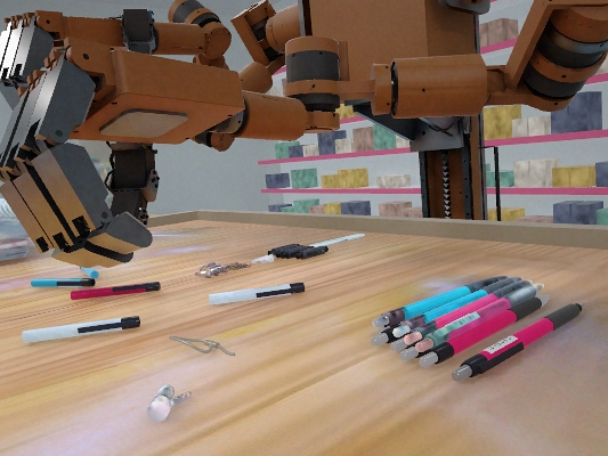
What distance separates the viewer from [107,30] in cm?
72.5

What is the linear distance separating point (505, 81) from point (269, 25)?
0.796 meters

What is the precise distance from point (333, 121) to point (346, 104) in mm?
485

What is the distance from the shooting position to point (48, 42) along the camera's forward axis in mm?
678

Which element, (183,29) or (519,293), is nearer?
(519,293)

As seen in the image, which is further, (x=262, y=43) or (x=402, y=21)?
(x=262, y=43)

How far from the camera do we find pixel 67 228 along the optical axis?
0.396 meters

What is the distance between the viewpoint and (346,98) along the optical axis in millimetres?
659

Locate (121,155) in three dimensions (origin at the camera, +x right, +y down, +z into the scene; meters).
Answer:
(-0.188, -0.075, 0.549)

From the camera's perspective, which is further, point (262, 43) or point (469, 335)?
point (262, 43)

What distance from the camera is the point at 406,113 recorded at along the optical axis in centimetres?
63.2

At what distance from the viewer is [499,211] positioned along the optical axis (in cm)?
121.1

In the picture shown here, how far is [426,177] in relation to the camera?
126.3cm

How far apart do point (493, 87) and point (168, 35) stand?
19.87 inches

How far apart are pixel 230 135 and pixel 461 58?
293 mm

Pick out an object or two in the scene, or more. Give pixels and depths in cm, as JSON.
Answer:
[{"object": "pink pen barrel", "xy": [152, 287], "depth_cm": 52.6}]

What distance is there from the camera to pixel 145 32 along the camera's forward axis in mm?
725

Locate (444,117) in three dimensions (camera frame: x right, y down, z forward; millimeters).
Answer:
(299, -235, 1101)
